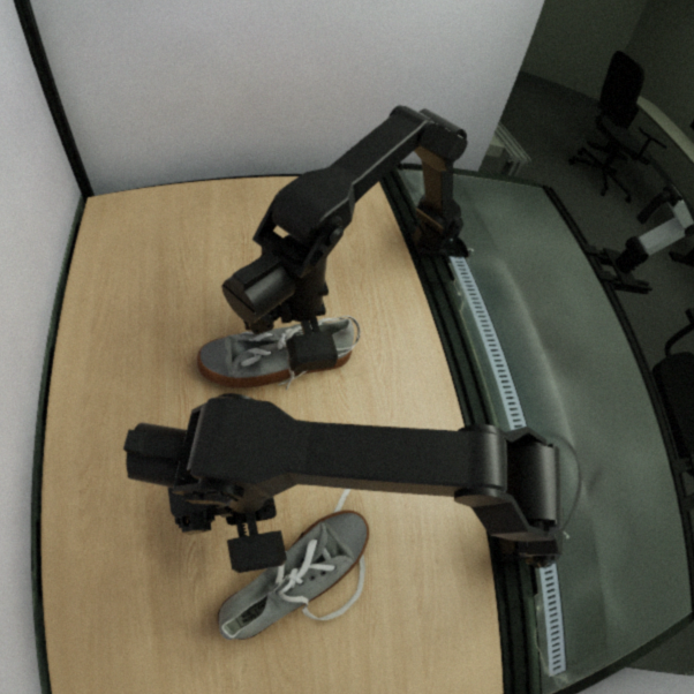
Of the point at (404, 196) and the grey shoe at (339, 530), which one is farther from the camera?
The point at (404, 196).
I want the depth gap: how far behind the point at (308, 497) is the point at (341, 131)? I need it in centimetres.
Approximately 35.8 centimetres.
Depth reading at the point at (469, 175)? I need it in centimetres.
Approximately 109.0 centimetres.
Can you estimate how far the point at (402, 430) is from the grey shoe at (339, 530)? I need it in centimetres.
Approximately 31.4 centimetres.
